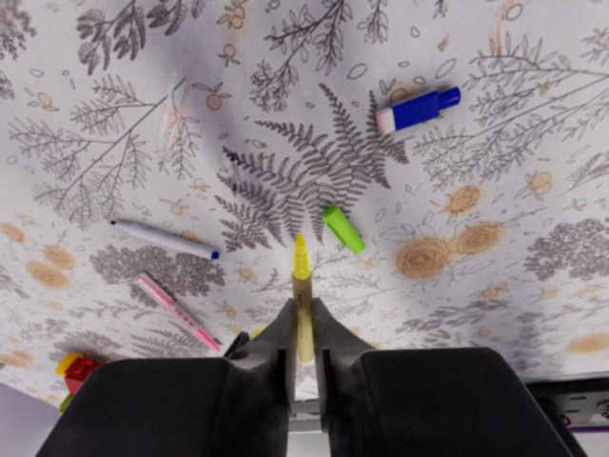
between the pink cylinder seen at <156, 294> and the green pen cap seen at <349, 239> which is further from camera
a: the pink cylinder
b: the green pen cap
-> a
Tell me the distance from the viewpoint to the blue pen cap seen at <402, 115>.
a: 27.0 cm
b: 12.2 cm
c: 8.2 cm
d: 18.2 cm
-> b
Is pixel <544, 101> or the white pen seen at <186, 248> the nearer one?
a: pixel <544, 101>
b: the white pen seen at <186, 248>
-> a
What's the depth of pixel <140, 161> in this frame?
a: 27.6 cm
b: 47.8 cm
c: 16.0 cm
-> c
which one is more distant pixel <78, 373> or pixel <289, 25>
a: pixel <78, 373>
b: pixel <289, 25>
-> a
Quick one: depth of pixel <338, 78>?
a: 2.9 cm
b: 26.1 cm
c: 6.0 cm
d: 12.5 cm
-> d
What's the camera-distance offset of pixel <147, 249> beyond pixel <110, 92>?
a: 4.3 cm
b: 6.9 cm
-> b
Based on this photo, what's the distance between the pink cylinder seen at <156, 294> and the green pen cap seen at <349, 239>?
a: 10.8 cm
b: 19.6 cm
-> b
